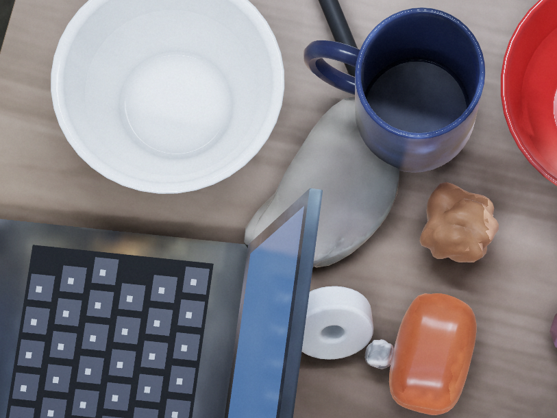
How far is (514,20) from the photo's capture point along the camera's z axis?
138.5 centimetres

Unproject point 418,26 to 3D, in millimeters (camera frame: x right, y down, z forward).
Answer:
(85, -111, 1299)

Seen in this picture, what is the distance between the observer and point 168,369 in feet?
4.374

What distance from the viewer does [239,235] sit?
1365 mm

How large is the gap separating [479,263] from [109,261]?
23.5 centimetres

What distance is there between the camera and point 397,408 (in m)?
1.341

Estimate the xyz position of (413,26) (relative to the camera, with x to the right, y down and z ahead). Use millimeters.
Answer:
(82, -111, 1299)

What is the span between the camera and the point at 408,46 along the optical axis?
134.5 cm

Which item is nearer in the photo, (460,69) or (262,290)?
(262,290)

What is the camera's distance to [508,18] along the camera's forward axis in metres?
1.386

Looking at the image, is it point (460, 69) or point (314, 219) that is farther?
point (460, 69)

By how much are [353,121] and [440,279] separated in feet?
0.377

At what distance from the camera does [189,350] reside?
1334mm

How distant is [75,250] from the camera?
4.427 feet

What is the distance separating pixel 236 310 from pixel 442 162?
159 mm

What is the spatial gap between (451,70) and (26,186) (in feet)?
0.933
